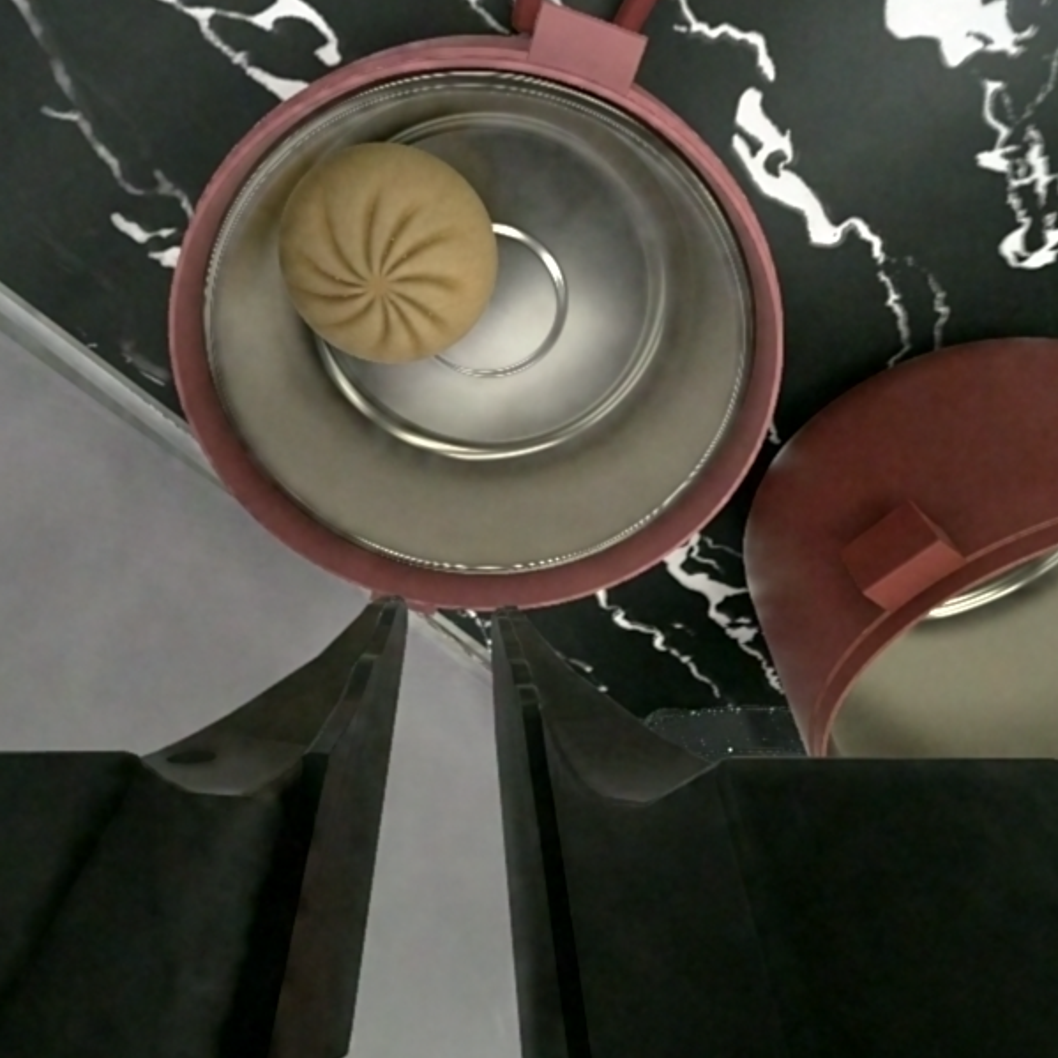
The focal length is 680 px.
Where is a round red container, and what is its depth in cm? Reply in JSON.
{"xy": [481, 491], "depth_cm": 23.4}
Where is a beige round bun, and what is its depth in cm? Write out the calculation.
Pixel: (408, 219)
Edges: (277, 253), (497, 253)
Size in the image = 497 - 277 = 220 px
Real size ≈ 5.8 cm
Distance from the camera = focal length × real size / size in the image = 680 × 5.8 / 220 = 17.9 cm
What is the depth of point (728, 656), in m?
0.30
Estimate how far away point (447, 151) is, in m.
0.19
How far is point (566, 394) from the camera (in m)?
0.23
